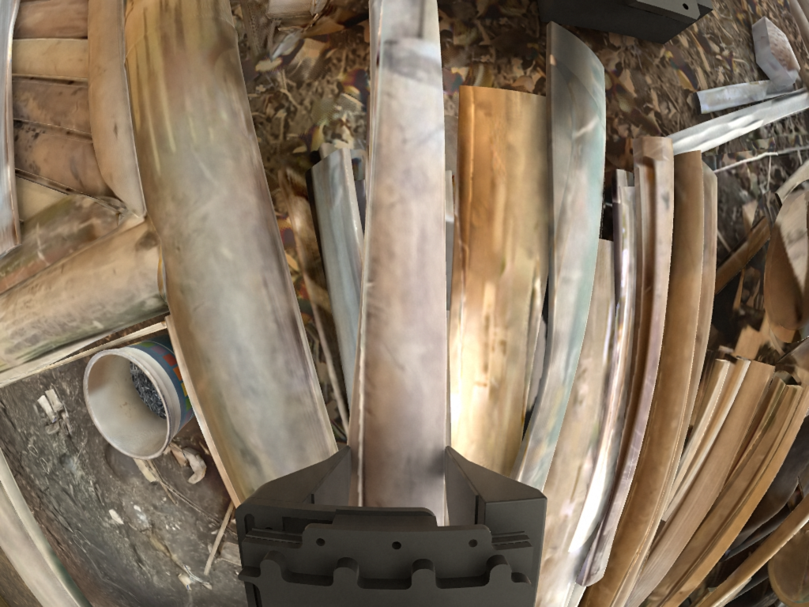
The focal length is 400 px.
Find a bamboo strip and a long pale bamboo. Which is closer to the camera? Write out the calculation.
Bamboo strip: at (649, 313), depth ≈ 26.1 cm
Long pale bamboo: at (397, 275), depth ≈ 17.2 cm
Depths: 17.2 < 26.1
Answer: long pale bamboo
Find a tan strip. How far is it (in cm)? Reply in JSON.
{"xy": [699, 494], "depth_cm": 27.1}
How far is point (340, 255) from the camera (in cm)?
30.3
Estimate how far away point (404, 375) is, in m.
0.17
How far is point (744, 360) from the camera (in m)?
0.25
